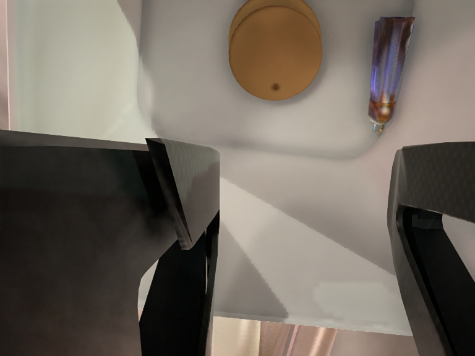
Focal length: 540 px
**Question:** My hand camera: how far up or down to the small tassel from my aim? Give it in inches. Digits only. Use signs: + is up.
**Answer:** +0.4

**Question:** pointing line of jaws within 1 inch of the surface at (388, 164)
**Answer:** No

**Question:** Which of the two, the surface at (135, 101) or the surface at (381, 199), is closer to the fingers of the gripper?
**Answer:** surface at (381, 199)

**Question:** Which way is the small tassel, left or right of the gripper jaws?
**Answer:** right

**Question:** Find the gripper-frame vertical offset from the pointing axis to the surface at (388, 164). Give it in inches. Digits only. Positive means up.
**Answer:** -0.6

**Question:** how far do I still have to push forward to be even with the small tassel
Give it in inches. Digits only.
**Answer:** 2.7

